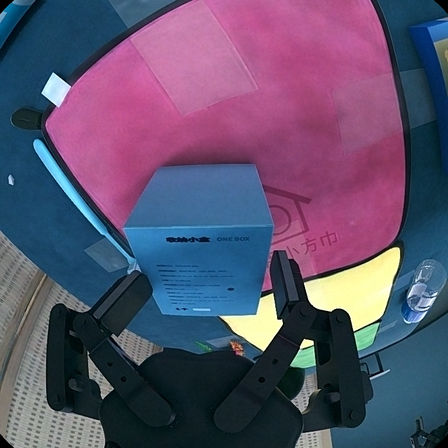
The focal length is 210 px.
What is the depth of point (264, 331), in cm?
33.2
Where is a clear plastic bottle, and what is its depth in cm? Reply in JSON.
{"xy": [428, 290], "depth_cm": 20.5}
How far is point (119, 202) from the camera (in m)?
0.169
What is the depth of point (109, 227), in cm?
19.1
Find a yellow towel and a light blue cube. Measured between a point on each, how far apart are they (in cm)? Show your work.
Yellow towel: at (359, 294), depth ≈ 26.9 cm
Light blue cube: at (202, 247), depth ≈ 10.0 cm
Difference in the image plane ≈ 24.2 cm
Depth difference = 26.9 − 10.0 = 16.9 cm
Total distance = √(difference in the image plane² + depth difference²) = √(24.2² + 16.9²) = 29.5 cm
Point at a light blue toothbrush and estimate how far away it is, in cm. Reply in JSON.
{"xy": [43, 150], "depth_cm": 12.8}
